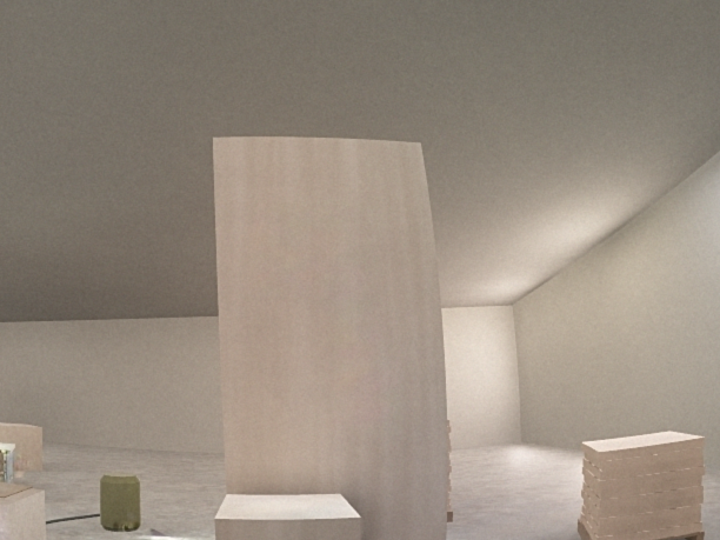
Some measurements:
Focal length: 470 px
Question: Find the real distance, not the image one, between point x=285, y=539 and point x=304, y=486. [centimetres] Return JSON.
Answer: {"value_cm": 2.1}

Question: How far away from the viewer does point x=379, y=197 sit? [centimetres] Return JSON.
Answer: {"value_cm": 10.0}

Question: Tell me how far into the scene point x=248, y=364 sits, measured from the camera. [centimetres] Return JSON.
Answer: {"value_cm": 8.5}

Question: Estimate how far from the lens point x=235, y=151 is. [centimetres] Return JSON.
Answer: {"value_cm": 9.7}

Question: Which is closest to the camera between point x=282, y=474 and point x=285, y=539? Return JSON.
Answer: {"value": "point x=285, y=539"}

